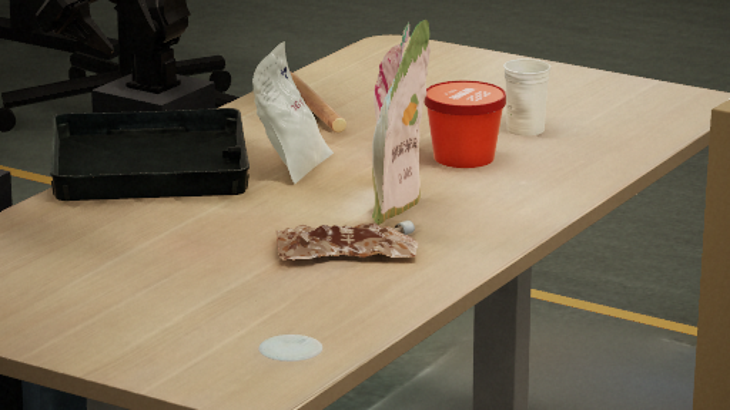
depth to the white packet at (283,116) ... 3.6 m
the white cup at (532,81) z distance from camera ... 3.7 m
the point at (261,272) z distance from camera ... 3.3 m
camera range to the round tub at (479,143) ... 3.6 m
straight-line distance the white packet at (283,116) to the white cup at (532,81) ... 0.4 m
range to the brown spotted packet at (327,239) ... 3.3 m
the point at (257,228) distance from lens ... 3.4 m
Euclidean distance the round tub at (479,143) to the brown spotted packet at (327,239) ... 0.4 m
